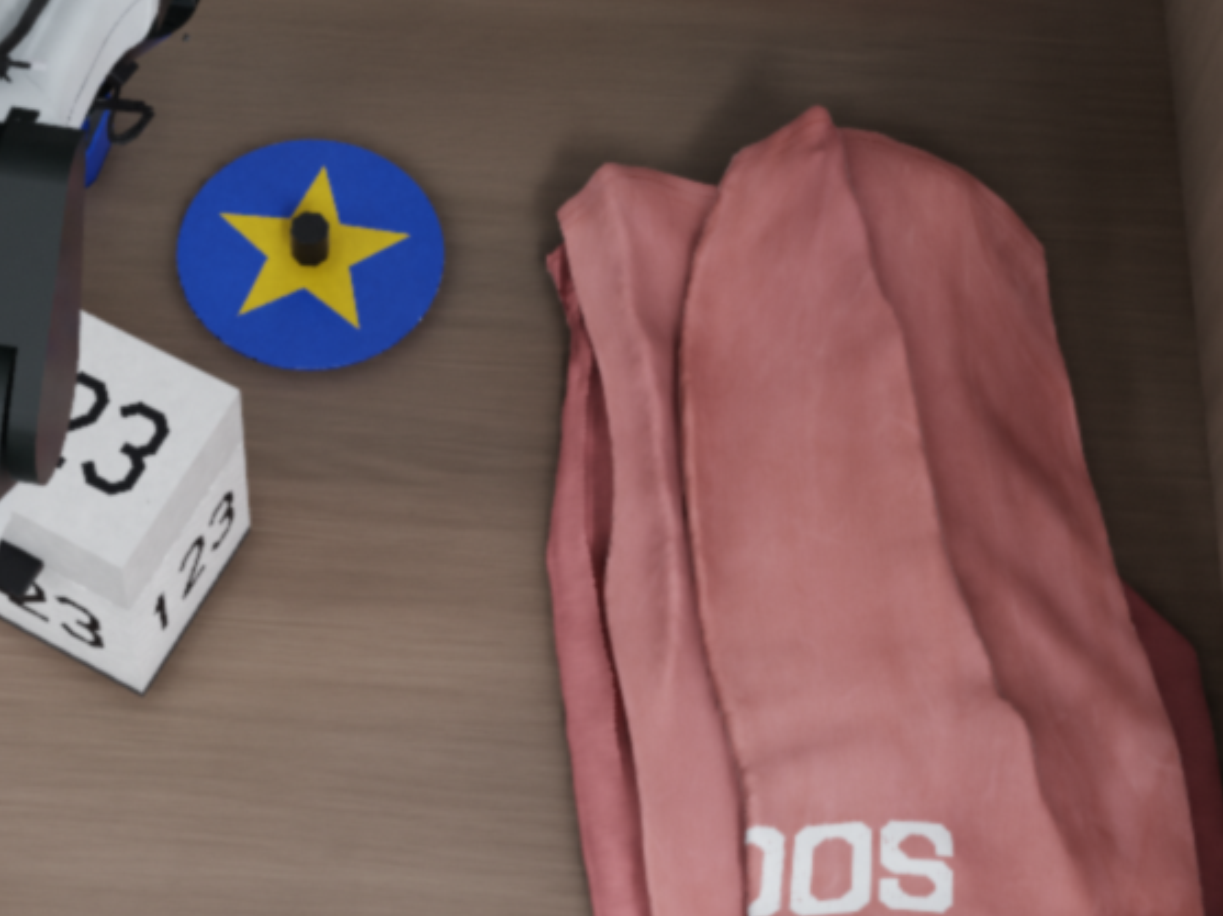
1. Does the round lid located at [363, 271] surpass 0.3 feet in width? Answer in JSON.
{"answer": true}
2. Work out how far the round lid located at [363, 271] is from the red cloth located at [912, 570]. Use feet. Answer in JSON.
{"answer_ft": 1.0}
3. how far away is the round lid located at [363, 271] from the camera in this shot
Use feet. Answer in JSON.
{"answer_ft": 4.5}
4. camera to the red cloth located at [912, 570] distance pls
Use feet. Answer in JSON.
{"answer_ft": 4.0}
